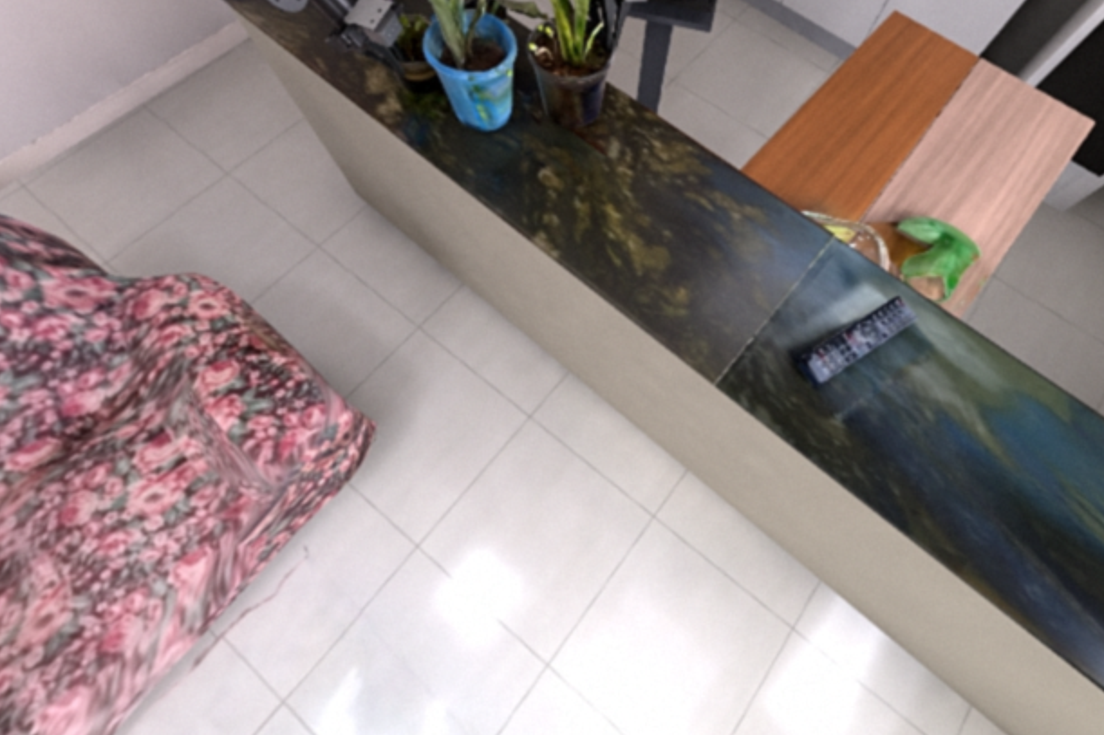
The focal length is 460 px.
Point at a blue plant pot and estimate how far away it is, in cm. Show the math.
Pixel: (470, 58)
Opposite edges: (422, 47), (488, 12)
Size in pixels = √((488 − 422)² + (47 − 12)²) = 75 px
True size ≈ 12.1 cm
Distance from the camera = focal length × true size / size in pixels = 460 × 12.1 / 75 = 74.2 cm
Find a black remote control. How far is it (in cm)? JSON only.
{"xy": [891, 322], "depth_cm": 70.2}
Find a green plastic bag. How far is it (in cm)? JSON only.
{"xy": [953, 266], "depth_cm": 101.0}
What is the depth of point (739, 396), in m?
0.679
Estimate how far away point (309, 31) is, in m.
0.870
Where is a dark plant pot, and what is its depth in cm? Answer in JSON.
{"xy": [573, 73], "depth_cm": 74.2}
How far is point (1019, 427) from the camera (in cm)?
68.3
